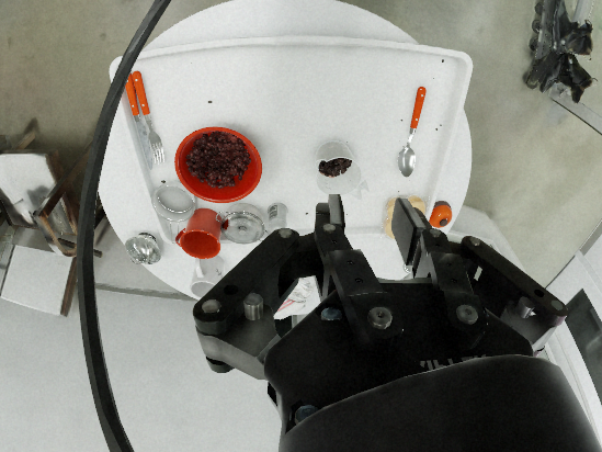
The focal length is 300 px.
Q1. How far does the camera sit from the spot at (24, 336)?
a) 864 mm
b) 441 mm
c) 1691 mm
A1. a

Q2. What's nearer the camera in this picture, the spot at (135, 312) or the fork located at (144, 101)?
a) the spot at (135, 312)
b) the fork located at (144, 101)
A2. b

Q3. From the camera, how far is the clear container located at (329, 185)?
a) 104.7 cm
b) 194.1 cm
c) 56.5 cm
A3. c

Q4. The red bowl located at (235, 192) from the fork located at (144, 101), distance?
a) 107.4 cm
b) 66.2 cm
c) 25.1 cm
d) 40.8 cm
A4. c

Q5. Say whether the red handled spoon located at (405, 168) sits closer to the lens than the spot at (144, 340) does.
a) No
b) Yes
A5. b

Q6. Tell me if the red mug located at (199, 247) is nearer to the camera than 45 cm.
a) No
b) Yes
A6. a

